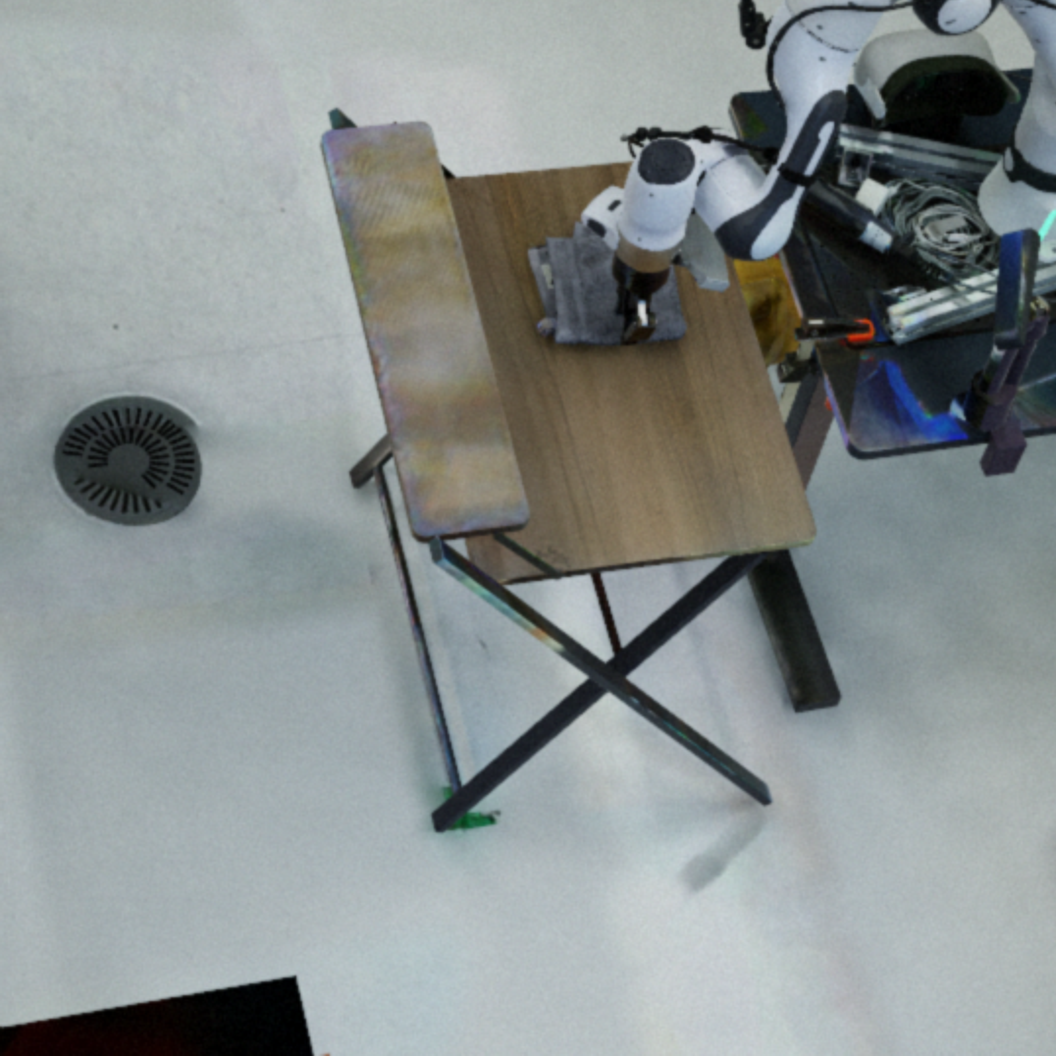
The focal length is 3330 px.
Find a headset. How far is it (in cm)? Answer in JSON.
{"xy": [931, 83], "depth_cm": 453.1}
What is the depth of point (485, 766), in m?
4.650
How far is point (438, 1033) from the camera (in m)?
4.569
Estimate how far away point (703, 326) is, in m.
4.420
